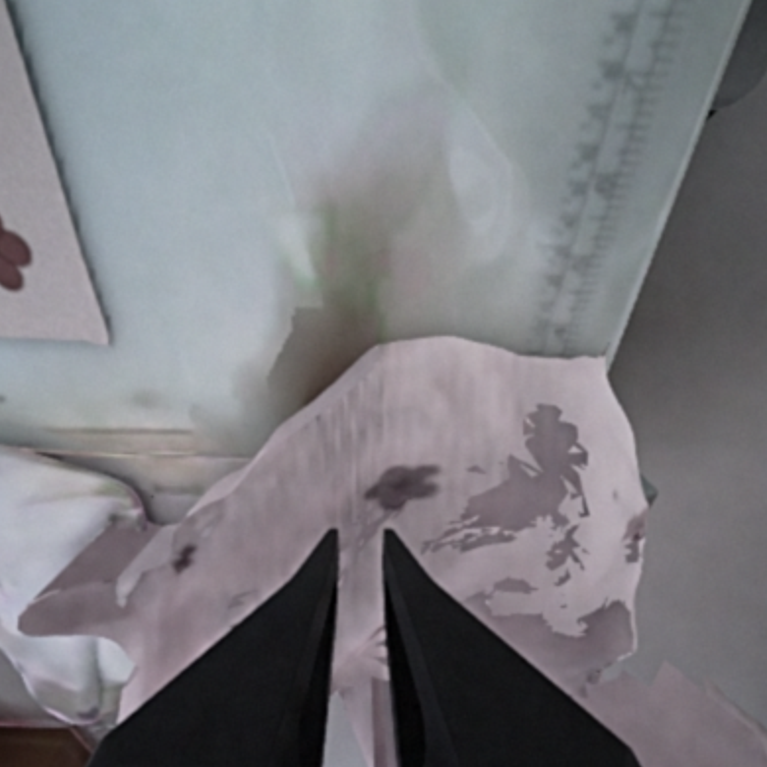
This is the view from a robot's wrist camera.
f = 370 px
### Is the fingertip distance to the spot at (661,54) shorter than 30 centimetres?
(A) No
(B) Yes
(B)

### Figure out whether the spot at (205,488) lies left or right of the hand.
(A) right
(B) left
(B)

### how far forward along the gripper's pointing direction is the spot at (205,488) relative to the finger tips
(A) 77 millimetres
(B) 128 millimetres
(A)

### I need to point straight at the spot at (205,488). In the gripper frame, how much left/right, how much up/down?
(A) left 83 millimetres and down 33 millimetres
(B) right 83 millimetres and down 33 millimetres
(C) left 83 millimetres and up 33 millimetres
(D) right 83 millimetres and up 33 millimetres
(A)

